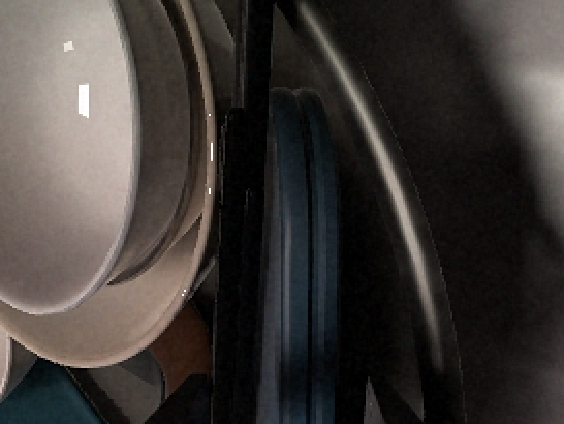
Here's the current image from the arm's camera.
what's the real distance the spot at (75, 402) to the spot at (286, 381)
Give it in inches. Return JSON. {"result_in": 8.1}
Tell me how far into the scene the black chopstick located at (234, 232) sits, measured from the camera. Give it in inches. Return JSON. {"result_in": 5.0}
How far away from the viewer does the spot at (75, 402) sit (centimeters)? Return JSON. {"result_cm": 26.5}
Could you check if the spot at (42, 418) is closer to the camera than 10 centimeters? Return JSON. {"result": false}
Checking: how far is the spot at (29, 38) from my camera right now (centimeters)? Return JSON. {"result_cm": 18.8}
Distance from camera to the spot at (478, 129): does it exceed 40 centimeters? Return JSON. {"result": false}
